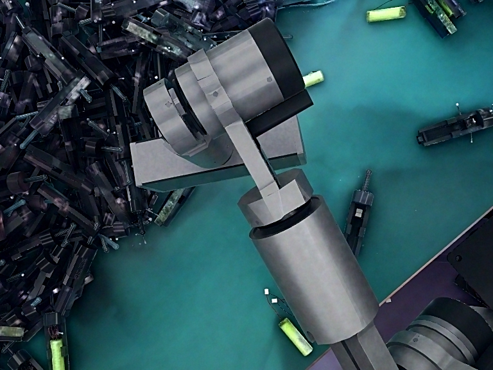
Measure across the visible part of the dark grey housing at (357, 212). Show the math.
True size ≈ 2.6 cm
Opposite edges: (348, 210), (368, 215)
Apparent size = √((368 − 348)² + (215 − 210)²) = 21 px
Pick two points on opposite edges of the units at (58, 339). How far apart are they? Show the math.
True size ≈ 2.7 cm
Opposite edges: (45, 341), (66, 339)
Apparent size = √((66 − 45)² + (341 − 339)²) = 21 px
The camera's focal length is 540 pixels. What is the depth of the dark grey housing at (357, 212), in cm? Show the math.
Distance from the camera = focal length × true size / apparent size = 540 × 2.6 / 21 = 66.9 cm
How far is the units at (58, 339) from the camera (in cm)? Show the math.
Distance from the camera = focal length × true size / apparent size = 540 × 2.7 / 21 = 69.4 cm
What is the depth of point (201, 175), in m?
0.510
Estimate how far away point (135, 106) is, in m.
0.727
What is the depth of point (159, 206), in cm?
73.6
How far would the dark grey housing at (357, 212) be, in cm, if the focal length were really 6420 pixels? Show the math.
Distance from the camera = focal length × true size / apparent size = 6420 × 2.6 / 21 = 794.9 cm
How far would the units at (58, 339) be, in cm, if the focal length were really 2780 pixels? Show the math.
Distance from the camera = focal length × true size / apparent size = 2780 × 2.7 / 21 = 357.4 cm
